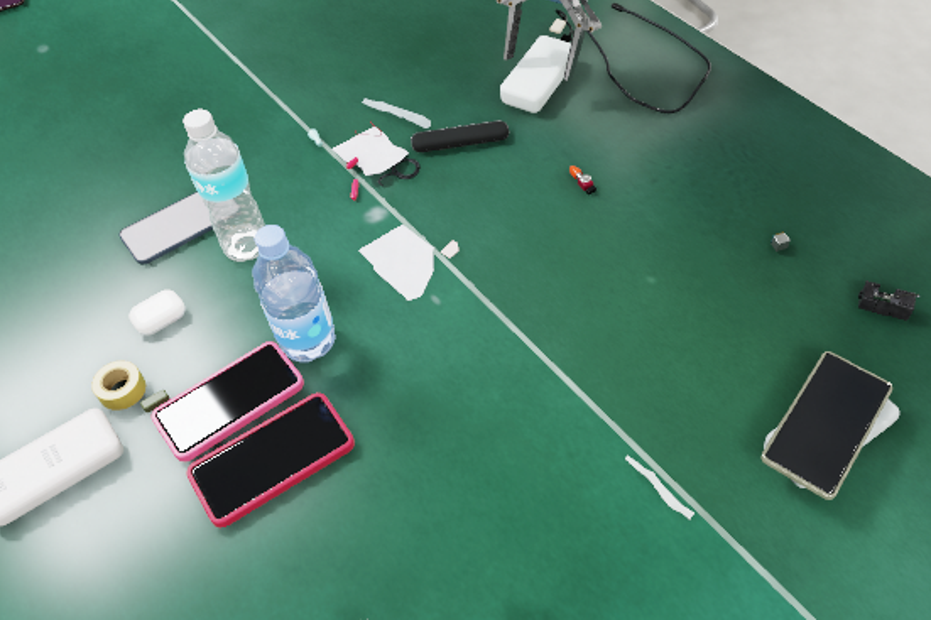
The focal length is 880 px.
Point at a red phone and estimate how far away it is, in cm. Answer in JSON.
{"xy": [264, 450], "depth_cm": 95.8}
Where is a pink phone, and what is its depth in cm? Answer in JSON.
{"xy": [193, 419], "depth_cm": 98.2}
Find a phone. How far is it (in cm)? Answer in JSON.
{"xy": [818, 426], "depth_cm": 94.2}
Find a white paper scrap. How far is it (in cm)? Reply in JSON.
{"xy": [408, 274], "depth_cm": 112.2}
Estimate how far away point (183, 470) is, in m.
0.959
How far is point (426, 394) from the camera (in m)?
1.016
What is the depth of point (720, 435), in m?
0.983
